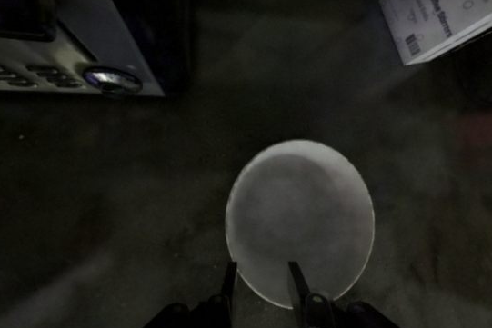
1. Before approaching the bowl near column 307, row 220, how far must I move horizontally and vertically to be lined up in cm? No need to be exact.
7 to the right, 0 up
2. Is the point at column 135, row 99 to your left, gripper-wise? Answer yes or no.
yes
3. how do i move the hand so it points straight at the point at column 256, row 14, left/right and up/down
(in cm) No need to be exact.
0 to the left, 33 up
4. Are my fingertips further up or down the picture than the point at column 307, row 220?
down
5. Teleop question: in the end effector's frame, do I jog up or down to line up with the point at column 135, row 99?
up
